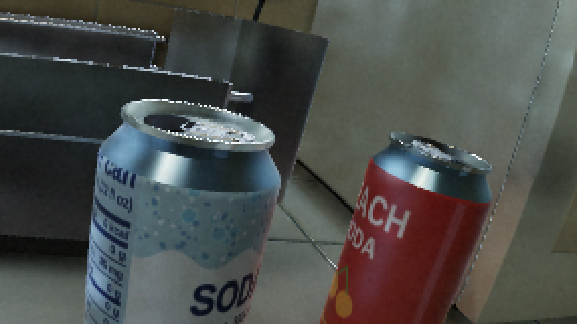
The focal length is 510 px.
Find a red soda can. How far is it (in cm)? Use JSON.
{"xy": [399, 197], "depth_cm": 22.6}
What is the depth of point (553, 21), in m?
0.258
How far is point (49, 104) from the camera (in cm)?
23.5
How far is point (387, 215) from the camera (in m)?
0.232
